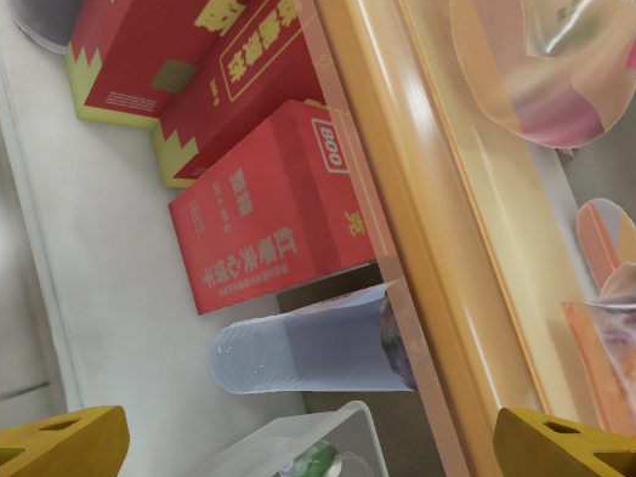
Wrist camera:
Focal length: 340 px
* **farther of pixel (340, 305) and pixel (399, 407):** Pixel (399, 407).
* **direct distance pixel (333, 284)–pixel (238, 50):** 0.245 m.
* **pixel (382, 399) z distance from camera:** 0.356 m.
* **pixel (238, 50) distance from viewpoint:** 0.286 m.
* **pixel (333, 284) depth estimate:** 0.391 m.
